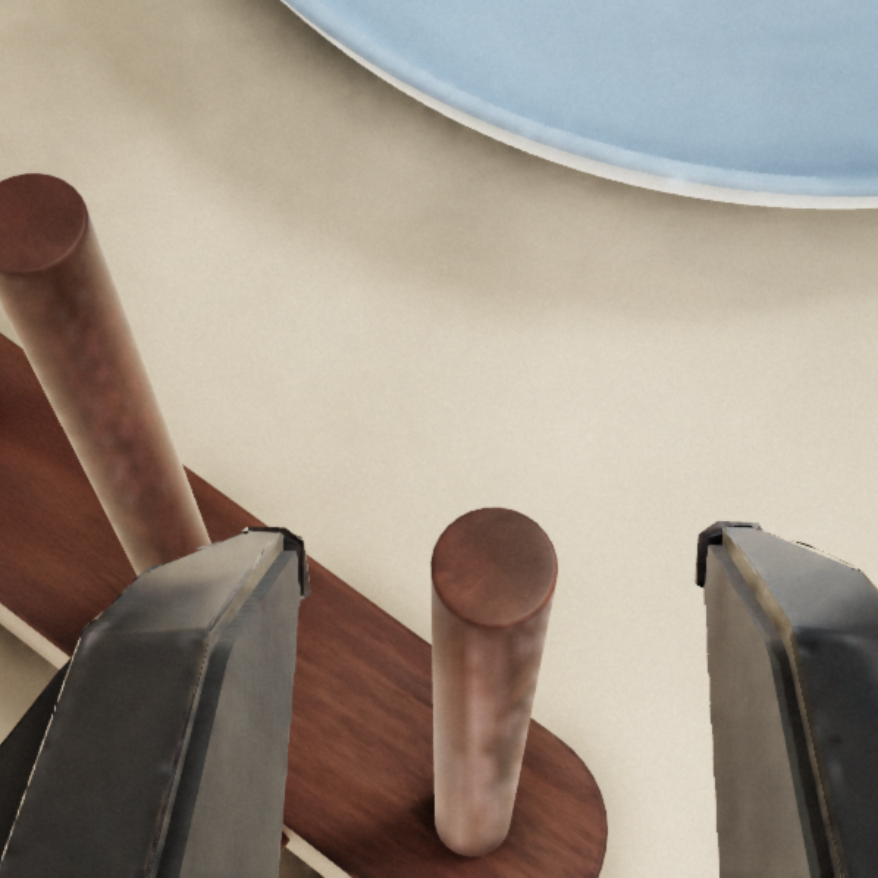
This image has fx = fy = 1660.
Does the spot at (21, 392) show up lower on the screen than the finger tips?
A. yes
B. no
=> B.
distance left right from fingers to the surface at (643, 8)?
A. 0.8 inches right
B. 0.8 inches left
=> A.
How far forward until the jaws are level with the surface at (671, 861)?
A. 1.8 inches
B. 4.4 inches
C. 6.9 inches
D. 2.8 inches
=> A.
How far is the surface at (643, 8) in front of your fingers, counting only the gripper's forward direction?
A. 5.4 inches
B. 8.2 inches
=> A.
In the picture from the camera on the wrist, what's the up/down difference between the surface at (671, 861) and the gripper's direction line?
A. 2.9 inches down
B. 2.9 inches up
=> A.
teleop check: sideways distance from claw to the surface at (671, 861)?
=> 0.8 inches right
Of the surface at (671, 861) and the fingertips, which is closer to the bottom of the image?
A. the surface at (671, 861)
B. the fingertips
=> A.
